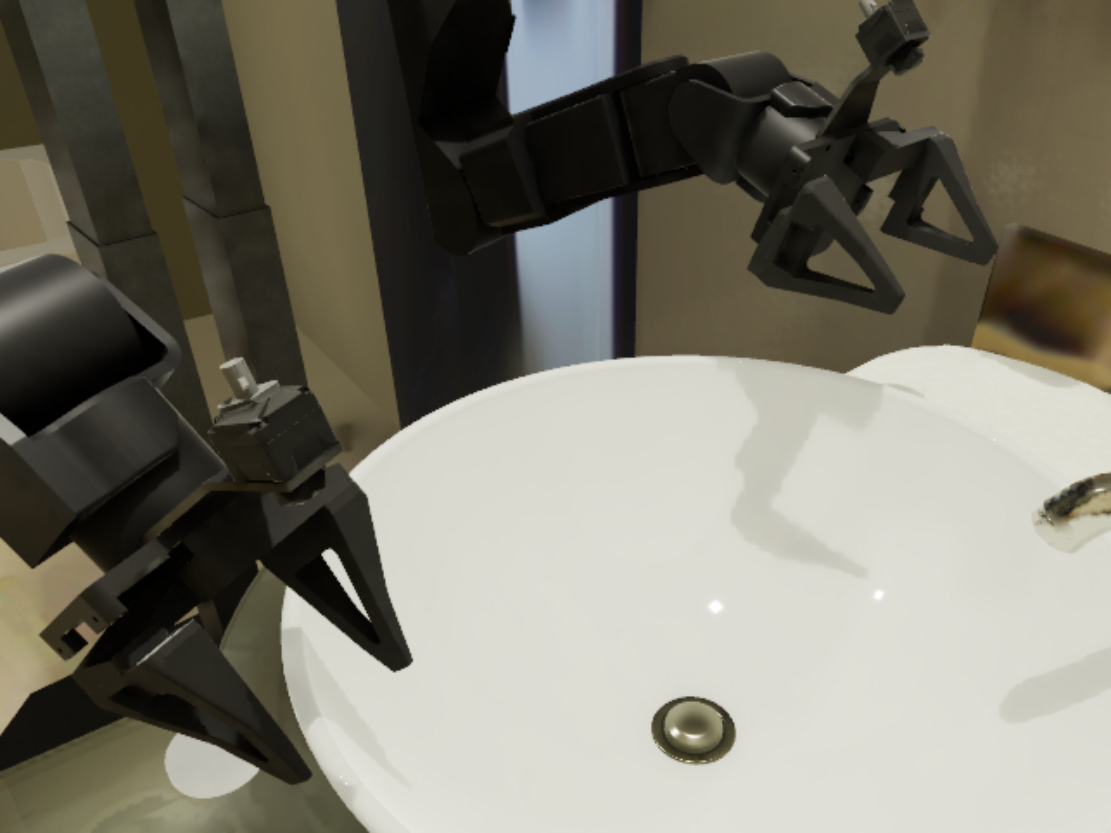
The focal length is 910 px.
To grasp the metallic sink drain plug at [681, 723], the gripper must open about 3.4 cm.
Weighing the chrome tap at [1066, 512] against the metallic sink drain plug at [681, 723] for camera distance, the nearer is the chrome tap.
